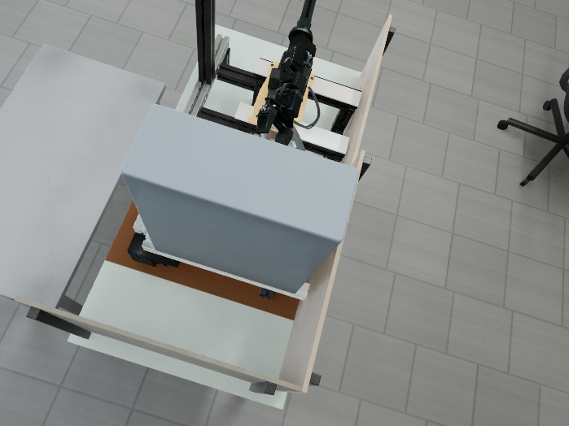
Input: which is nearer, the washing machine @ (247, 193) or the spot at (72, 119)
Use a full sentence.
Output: Looking at the washing machine @ (247, 193) and the spot at (72, 119), the camera sits closer to the washing machine @ (247, 193).
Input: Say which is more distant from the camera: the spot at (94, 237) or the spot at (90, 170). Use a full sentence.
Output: Measured from the camera, the farther of the spot at (94, 237) and the spot at (90, 170) is the spot at (94, 237).
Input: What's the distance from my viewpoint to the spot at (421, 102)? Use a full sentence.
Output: In this image, the depth of the spot at (421, 102) is roughly 2.57 metres.
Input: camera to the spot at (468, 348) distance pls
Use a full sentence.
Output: The range from the camera to the spot at (468, 348) is 2.06 metres.
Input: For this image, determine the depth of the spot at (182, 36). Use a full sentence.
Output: The distance from the camera to the spot at (182, 36) is 2.49 metres.
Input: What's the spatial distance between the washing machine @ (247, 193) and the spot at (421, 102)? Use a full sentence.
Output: The Euclidean distance from the washing machine @ (247, 193) to the spot at (421, 102) measures 2.13 metres.
